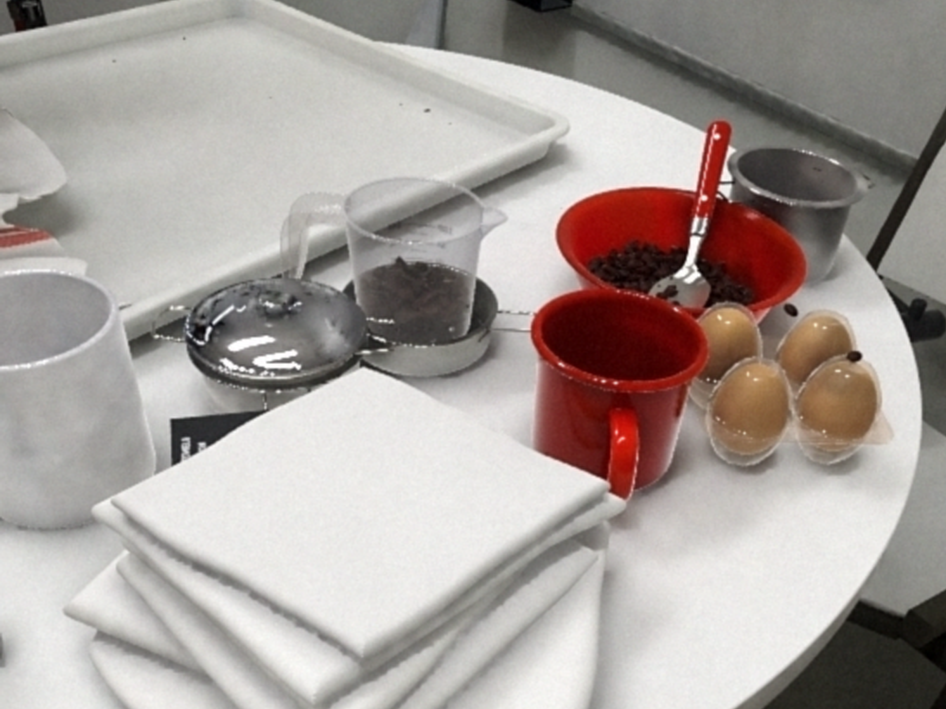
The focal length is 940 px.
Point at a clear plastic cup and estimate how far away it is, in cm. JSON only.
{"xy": [414, 230], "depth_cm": 59.8}
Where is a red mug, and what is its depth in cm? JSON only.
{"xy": [594, 393], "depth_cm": 46.2}
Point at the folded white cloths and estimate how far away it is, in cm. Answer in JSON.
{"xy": [370, 504], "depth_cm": 38.3}
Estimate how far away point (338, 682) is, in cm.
32.4
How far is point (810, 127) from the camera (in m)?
1.400
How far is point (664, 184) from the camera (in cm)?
80.5
